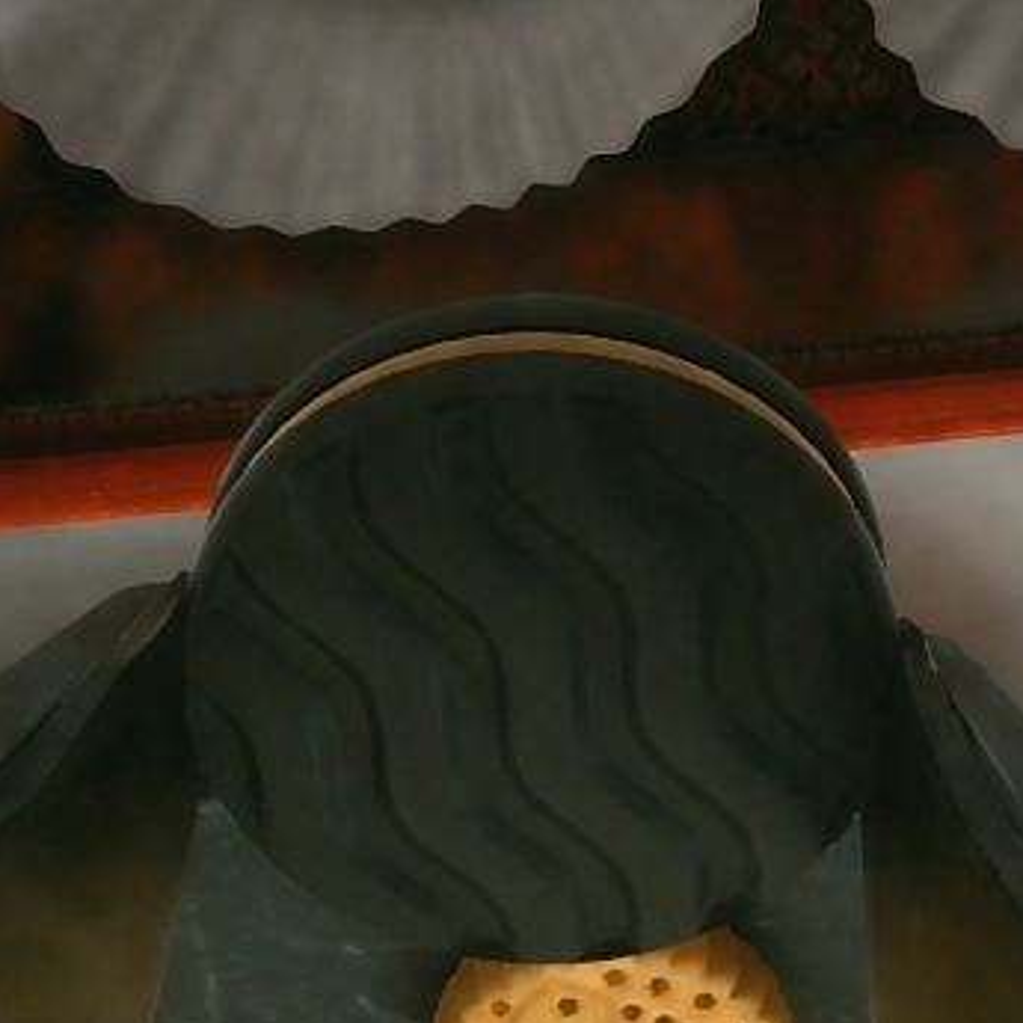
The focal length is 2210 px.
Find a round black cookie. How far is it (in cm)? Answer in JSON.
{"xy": [508, 763], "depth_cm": 14.3}
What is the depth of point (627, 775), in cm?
14.4
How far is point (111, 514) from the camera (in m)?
0.193
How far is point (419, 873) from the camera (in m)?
0.148
